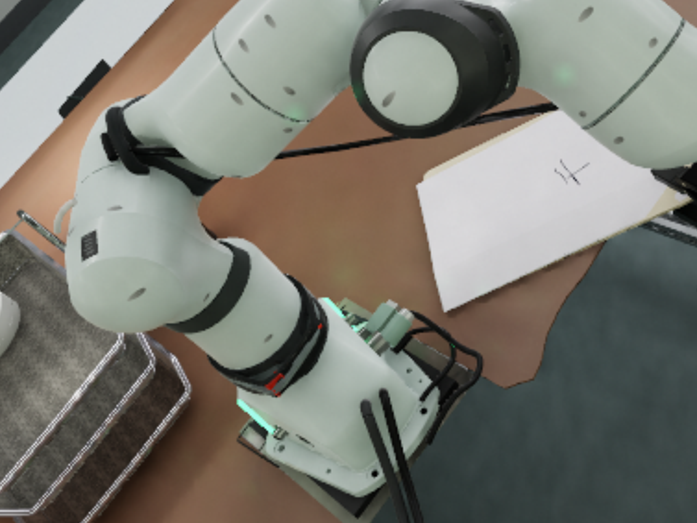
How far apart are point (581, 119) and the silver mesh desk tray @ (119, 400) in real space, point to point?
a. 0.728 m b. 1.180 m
a. 0.728 m

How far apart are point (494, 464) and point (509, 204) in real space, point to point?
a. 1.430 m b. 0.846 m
b. 0.846 m

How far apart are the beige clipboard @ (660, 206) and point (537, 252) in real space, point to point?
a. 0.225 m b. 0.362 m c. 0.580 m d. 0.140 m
d. 0.140 m

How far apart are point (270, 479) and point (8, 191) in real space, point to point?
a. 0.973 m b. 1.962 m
a. 0.973 m

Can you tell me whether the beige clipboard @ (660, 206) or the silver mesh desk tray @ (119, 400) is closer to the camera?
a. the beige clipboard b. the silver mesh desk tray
a. the beige clipboard

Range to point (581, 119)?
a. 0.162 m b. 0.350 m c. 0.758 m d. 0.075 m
c. 0.758 m

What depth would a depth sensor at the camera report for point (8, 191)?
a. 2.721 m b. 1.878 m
b. 1.878 m

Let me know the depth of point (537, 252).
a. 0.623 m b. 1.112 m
b. 1.112 m

